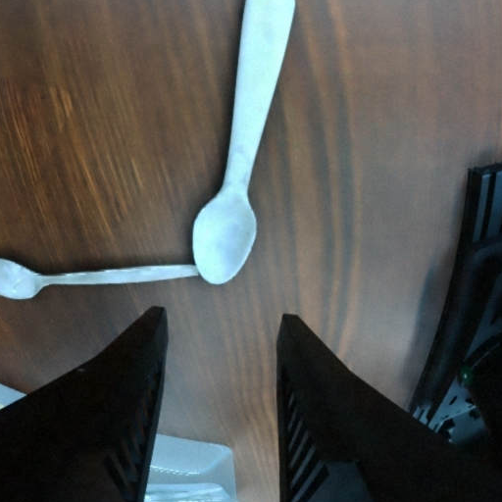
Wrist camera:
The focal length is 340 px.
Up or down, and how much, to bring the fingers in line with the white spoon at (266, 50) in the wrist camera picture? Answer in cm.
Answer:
7.7 up
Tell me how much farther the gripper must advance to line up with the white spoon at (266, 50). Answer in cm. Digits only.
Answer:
8.3
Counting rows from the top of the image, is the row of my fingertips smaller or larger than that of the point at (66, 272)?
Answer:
larger
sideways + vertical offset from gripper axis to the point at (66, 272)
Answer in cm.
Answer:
10.2 left, 5.2 down
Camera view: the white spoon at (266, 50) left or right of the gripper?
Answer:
right
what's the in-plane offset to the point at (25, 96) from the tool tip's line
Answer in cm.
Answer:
10.7 left, 6.0 up
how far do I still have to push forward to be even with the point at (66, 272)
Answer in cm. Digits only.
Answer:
9.0
